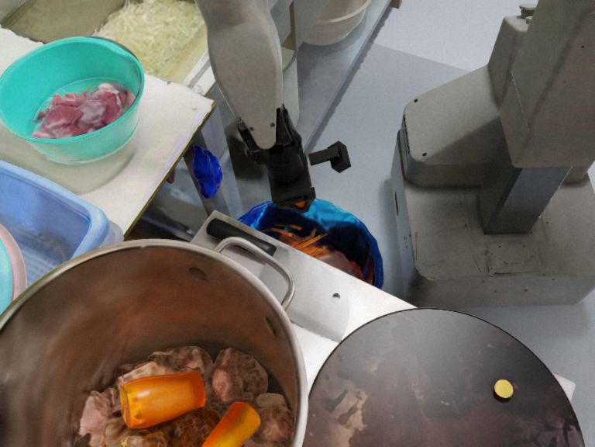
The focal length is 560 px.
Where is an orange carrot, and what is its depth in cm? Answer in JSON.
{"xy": [248, 421], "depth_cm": 68.7}
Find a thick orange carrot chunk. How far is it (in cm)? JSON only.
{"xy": [163, 402], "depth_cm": 66.8}
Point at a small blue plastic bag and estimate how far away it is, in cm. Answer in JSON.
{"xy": [206, 169], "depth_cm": 109.2}
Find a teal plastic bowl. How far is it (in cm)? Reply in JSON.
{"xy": [109, 60], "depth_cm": 94.8}
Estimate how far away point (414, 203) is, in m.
1.492
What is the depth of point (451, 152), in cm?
140.5
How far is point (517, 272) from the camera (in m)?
1.379
